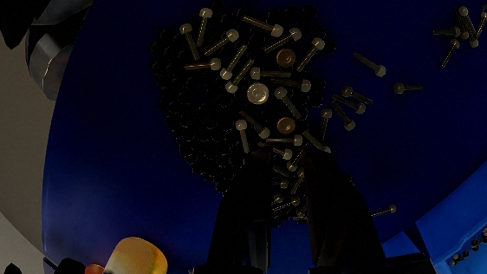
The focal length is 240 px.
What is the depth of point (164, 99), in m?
0.130
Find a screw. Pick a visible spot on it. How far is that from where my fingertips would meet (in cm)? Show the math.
Where the fingertips would meet: at (285, 153), depth ≈ 10.9 cm
Screw: at (303, 88), depth ≈ 11.6 cm
Forward = object depth - fingertip depth = 11.6 - 10.9 = 0.7 cm
Right of the fingertips ≈ 1.0 cm
Down from the fingertips ≈ -3.2 cm
Straight-line distance = √(forward² + right² + down²) = √(0.7² + 1.0² + (-3.2)²) = 3.4 cm
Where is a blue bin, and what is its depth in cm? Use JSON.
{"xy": [453, 233], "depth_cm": 12.8}
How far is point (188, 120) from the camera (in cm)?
13.1
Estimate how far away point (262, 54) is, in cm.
11.6
